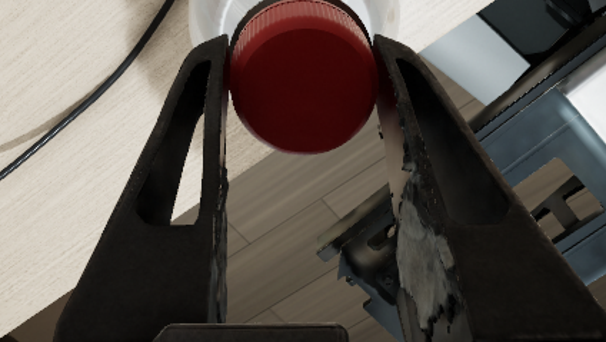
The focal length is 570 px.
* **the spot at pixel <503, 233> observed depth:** 3.0 in
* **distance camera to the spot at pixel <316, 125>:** 4.5 in
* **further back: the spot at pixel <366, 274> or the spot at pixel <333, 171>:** the spot at pixel <333, 171>
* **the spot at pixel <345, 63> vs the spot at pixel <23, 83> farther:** the spot at pixel <23, 83>
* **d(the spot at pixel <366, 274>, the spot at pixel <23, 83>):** 11.0 in
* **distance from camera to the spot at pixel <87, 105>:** 14.0 in
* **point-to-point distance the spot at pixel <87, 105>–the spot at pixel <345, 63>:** 11.4 in
